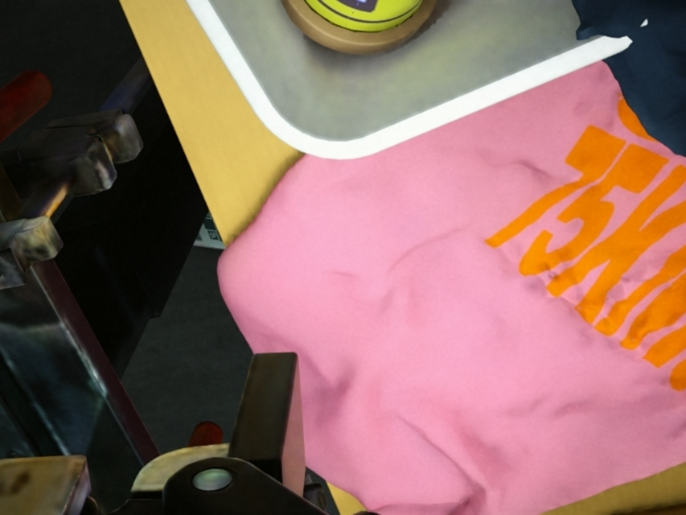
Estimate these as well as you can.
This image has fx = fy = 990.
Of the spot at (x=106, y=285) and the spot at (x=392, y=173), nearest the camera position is the spot at (x=392, y=173).
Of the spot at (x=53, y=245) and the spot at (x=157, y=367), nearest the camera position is the spot at (x=53, y=245).
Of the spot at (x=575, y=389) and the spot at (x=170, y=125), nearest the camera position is the spot at (x=575, y=389).
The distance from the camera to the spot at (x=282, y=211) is 475 millimetres.
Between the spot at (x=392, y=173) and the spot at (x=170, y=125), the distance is 345 millimetres.
